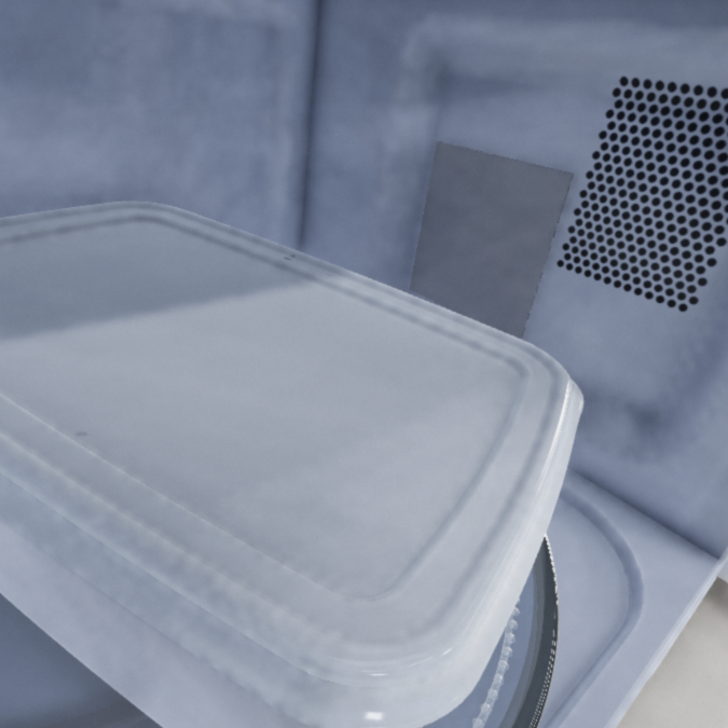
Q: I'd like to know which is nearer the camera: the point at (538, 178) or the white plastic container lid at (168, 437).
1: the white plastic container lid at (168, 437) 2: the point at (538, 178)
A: 1
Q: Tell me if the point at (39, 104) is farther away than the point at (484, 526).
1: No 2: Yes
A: 2
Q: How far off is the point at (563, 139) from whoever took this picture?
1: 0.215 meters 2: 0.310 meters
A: 1
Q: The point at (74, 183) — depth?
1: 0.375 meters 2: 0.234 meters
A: 2
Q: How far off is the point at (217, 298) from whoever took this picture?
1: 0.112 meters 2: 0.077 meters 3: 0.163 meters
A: 3
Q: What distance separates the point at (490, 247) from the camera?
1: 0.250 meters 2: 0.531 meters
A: 1
